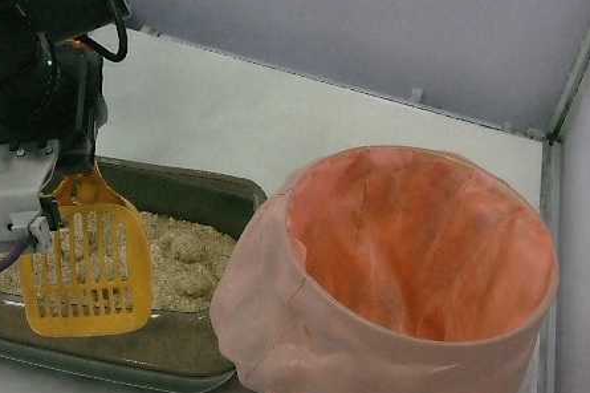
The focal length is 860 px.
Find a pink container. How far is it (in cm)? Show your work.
Position in the image: (512, 251)
Endpoints: (241, 233), (535, 346)
Size in pixels = sqrt((535 - 241)**2 + (346 - 233)**2) = 315 px
True size ~ 26.6 cm
Depth = focal length * true size / size in pixels = 860 * 26.6 / 315 = 72.6 cm
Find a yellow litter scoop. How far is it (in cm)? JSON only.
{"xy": [137, 250], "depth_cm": 67.9}
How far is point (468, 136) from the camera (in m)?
1.282
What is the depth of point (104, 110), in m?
0.709
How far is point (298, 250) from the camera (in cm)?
68.5
